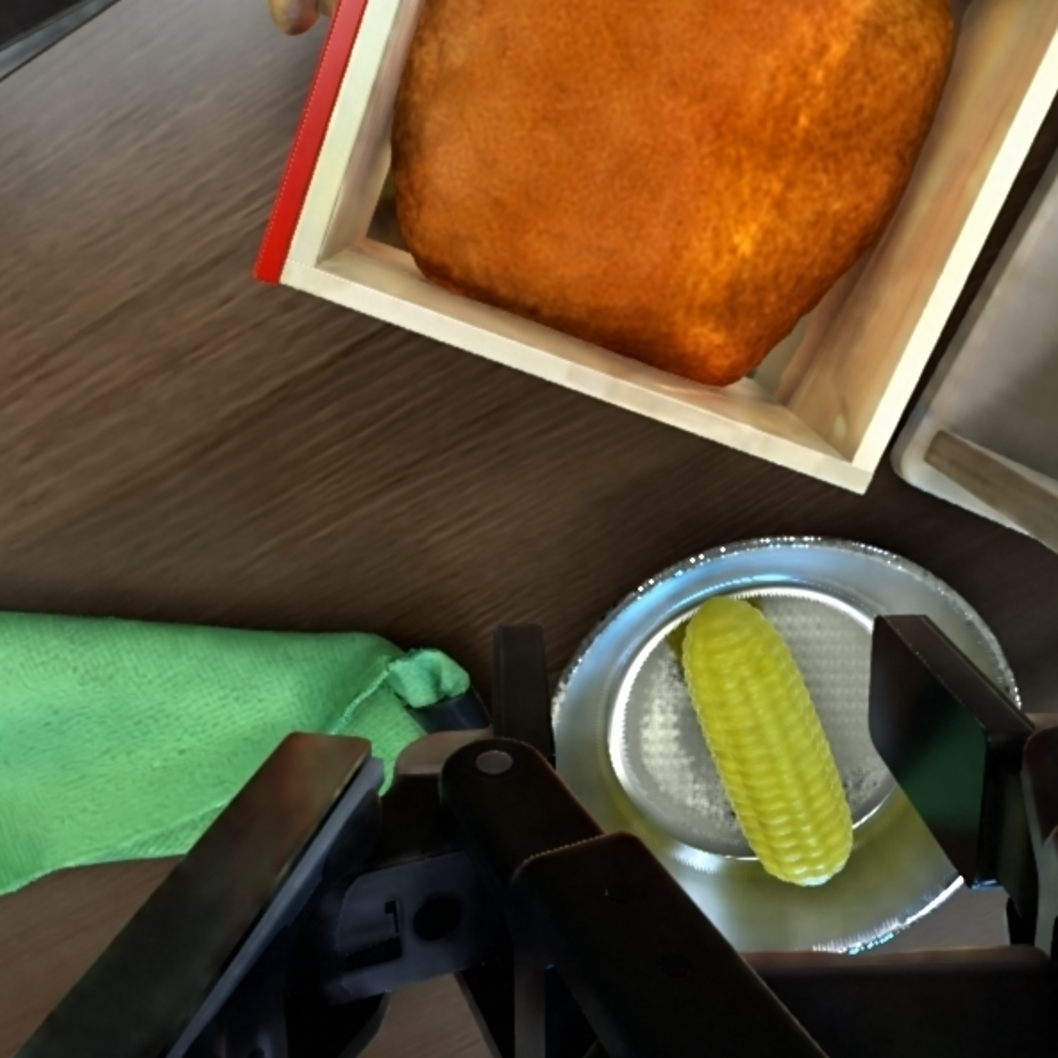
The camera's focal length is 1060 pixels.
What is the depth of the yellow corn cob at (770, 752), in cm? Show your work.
Actual span ≈ 8.8 cm
Endpoints: (711, 597), (820, 882)
Apparent span = √((820 − 711)² + (882 − 597)²) = 305 px
Distance from the camera = focal length × actual span ÷ apparent span = 1060 × 8.8 ÷ 305 = 30.6 cm
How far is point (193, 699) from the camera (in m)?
0.30
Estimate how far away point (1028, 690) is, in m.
0.32
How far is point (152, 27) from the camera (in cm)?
27.6
